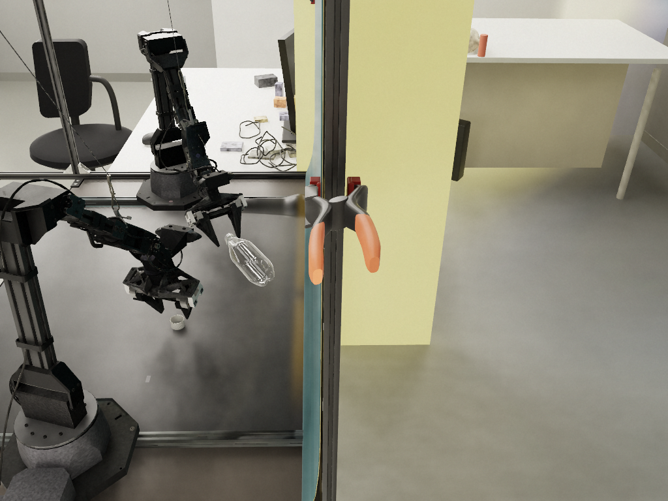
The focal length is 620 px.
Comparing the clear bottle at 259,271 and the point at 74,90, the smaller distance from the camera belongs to the clear bottle at 259,271.
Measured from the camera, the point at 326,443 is 0.81 metres away.
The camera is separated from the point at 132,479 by 1.01 metres.
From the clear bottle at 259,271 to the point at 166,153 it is 0.52 metres.
